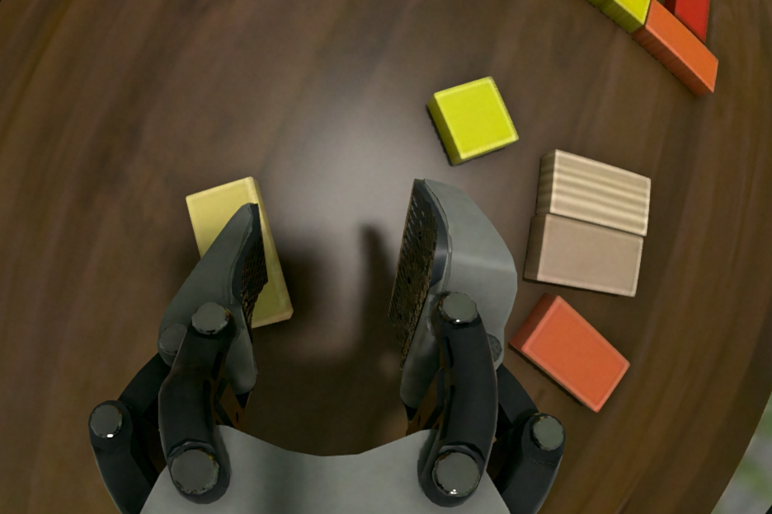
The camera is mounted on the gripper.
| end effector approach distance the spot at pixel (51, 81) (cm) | 8.9 |
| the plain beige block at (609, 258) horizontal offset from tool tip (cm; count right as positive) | 12.9 |
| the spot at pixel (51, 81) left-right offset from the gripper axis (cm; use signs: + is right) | -14.9 |
